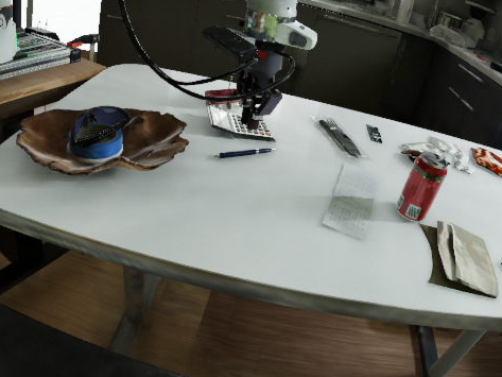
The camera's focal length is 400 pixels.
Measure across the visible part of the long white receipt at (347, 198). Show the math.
True size: about 7.9 cm
Edge pixels: (333, 193), (372, 208)
Apparent size = sqrt((372 - 333)^2 + (208 - 193)^2) = 42 px
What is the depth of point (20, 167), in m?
0.62
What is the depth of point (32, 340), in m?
0.55
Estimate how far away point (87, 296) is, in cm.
123.5
